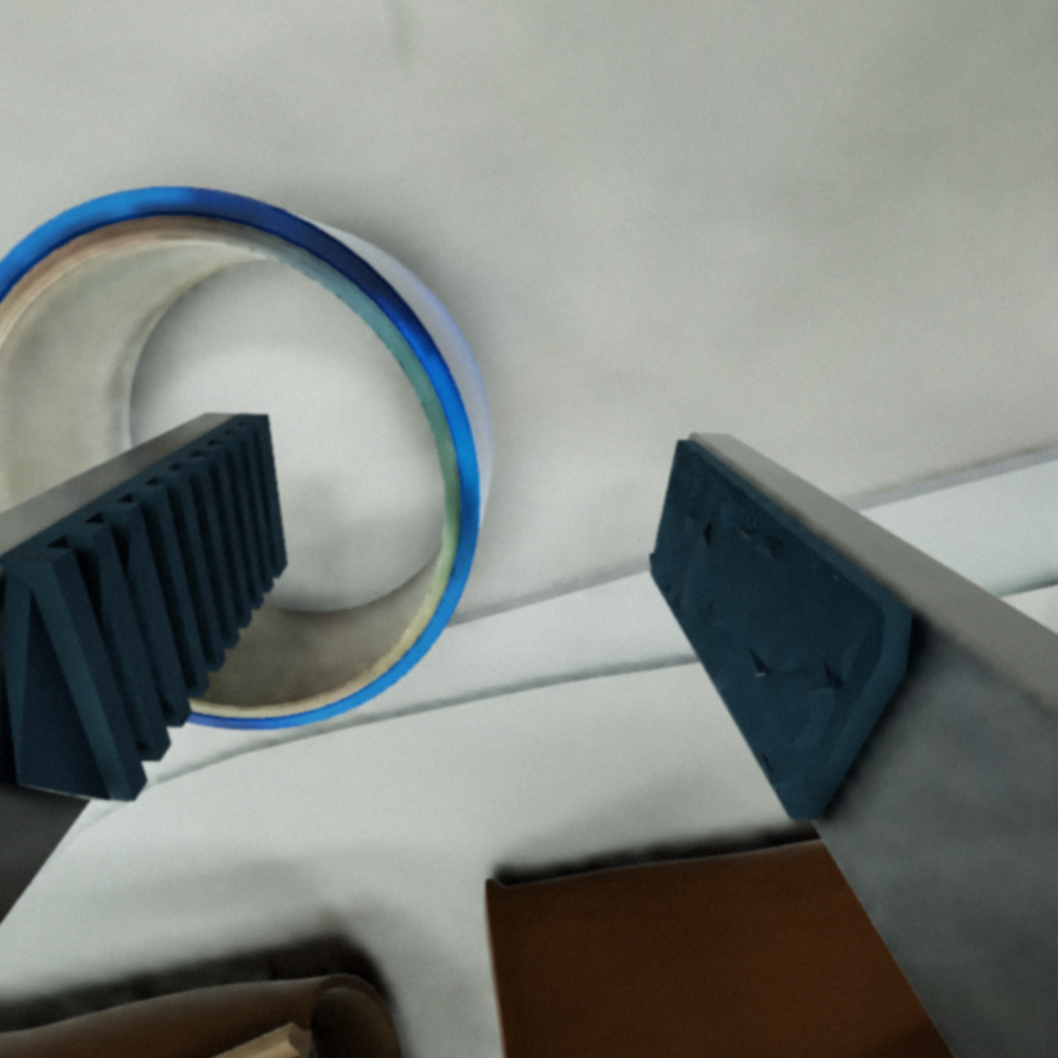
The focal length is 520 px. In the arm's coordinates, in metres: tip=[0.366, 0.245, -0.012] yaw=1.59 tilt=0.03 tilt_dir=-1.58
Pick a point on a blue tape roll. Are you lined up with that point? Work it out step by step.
Blue tape roll: at (9, 406)
Spot straight below the gripper: (469, 487)
Error right in the image ≈ -0.074 m
Error up in the image ≈ 0.008 m
Image right, in the arm's axes = (cos(yaw), sin(yaw)) = (cos(1.59), sin(1.59)) = (-0.019, 1.000)
Image up, in the arm's axes = (-sin(yaw), cos(yaw)) = (-1.000, -0.019)
Move = error right × image right + error up × image up = -0.074 × (-0.019, 1.000) + 0.008 × (-1.000, -0.019) = (-0.007, -0.074) m
New position = tip + move = (0.366, 0.245) + (-0.007, -0.074) = (0.359, 0.171) m
Distance to move = √((-0.007)² + (-0.074)²) = 0.074 m
Lined up (within 0.02 m)? 0.074 ≥ 0.02, so no
